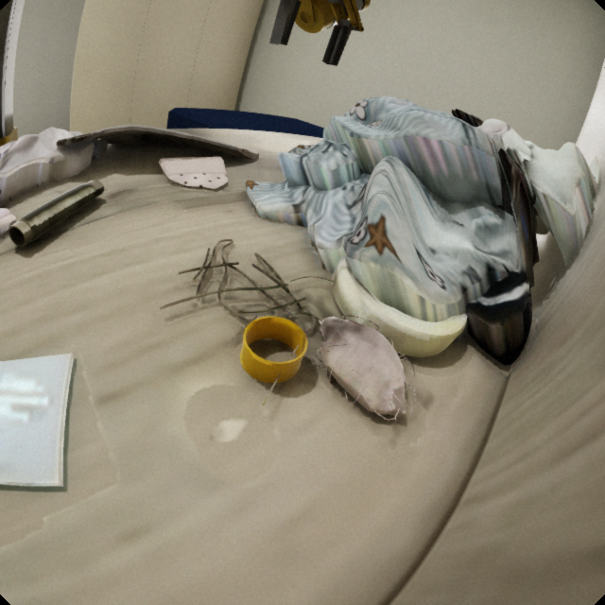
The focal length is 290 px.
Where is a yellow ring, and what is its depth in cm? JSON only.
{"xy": [252, 362], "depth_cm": 7.6}
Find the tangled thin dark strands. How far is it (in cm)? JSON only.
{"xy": [288, 291], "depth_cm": 10.6}
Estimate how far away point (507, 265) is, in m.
0.126
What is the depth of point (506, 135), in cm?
14.4
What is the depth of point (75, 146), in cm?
14.7
